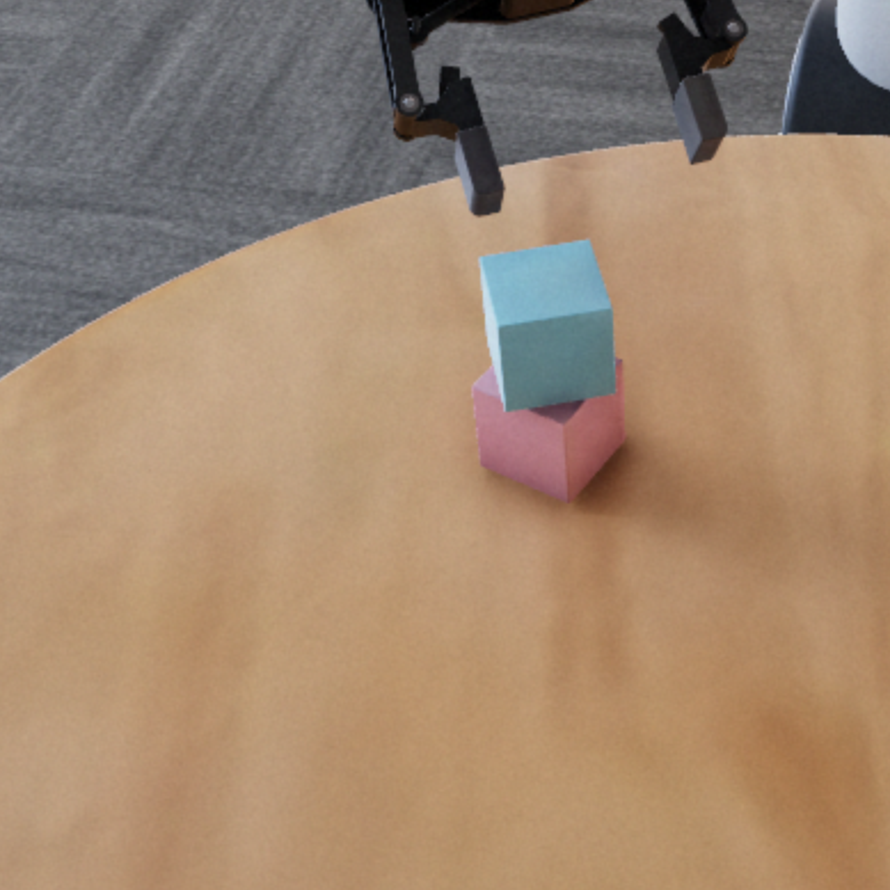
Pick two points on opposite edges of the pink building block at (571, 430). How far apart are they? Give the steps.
Actual span ≈ 4.2 cm
Edge pixels: (475, 436), (624, 428)
Span in pixels = √((624 - 475)² + (436 - 428)²) = 149 px
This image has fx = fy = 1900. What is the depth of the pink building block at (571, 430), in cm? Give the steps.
Depth = focal length × actual span / span in pixels = 1900 × 4.2 / 149 = 53.6 cm
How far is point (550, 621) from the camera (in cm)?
48.5
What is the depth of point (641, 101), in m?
2.024
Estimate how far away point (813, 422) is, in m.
0.535
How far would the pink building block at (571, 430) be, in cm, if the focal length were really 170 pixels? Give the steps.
Depth = focal length × actual span / span in pixels = 170 × 4.2 / 149 = 4.8 cm
